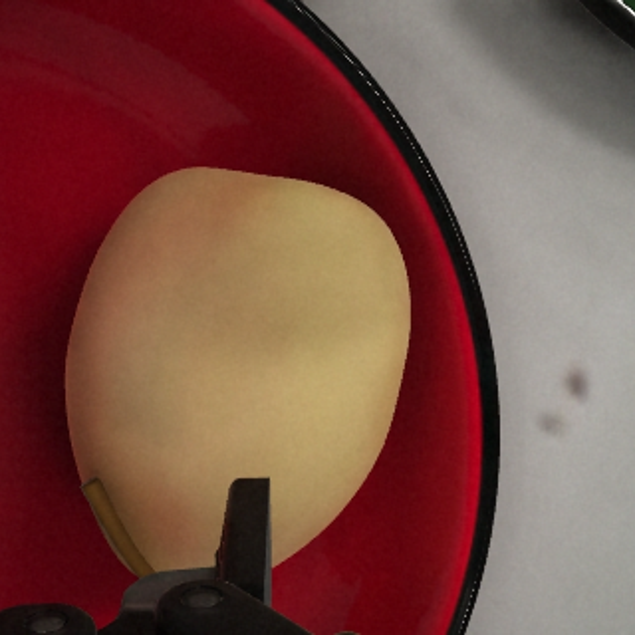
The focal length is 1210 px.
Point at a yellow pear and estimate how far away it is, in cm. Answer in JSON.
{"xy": [163, 344], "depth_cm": 22.6}
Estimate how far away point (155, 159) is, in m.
0.285
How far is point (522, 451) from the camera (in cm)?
30.4
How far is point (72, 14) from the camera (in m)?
0.272
